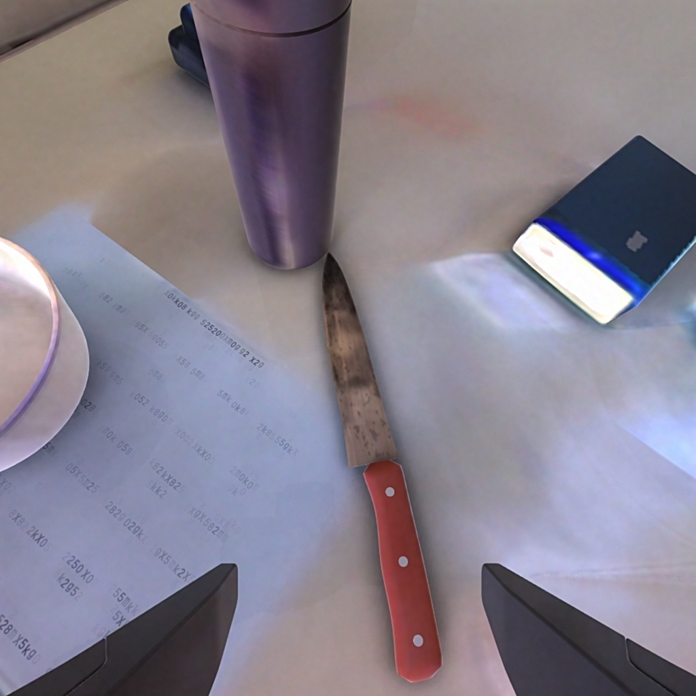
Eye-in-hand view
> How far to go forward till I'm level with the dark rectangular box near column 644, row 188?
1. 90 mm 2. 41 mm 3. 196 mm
3.
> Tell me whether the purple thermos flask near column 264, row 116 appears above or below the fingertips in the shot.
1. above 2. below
1.
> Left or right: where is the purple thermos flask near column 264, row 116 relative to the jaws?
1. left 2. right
1.
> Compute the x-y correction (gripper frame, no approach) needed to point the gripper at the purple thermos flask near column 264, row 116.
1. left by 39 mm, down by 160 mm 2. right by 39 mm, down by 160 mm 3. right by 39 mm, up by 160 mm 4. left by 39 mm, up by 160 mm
4.
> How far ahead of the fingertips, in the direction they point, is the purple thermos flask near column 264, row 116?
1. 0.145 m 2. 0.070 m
2.
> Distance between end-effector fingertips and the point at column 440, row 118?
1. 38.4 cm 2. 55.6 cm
1.
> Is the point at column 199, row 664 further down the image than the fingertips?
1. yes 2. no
1.
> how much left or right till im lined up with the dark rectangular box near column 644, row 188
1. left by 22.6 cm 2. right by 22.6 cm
2.
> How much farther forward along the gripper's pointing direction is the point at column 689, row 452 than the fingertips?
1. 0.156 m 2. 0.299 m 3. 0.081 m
1.
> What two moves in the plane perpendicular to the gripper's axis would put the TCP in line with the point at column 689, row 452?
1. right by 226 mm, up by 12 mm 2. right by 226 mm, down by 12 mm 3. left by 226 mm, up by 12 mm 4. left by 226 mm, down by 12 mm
2.
